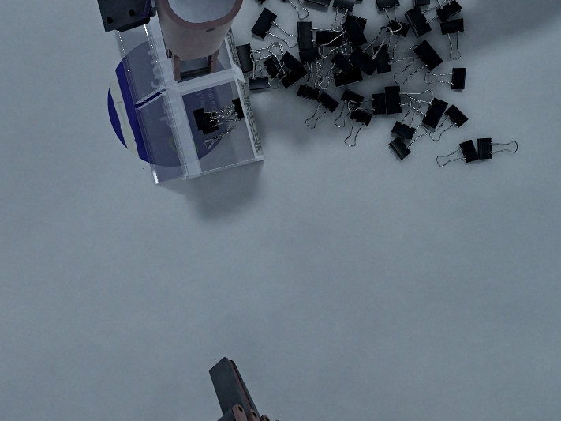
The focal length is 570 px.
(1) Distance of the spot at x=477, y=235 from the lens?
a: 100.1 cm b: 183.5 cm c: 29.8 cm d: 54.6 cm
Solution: d: 54.6 cm
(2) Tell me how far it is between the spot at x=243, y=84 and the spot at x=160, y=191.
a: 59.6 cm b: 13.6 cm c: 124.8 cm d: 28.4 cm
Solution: b: 13.6 cm
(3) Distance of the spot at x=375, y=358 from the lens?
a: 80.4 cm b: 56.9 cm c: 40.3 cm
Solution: b: 56.9 cm
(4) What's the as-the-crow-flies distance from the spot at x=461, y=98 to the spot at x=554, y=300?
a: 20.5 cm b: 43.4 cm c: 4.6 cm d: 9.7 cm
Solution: a: 20.5 cm
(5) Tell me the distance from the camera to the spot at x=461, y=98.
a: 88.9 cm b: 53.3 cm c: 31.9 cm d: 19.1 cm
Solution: b: 53.3 cm
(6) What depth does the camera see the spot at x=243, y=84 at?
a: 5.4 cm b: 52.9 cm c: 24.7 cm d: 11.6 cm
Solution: b: 52.9 cm
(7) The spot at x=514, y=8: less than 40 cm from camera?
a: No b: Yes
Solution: a: No
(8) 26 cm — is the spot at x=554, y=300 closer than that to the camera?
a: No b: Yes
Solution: a: No
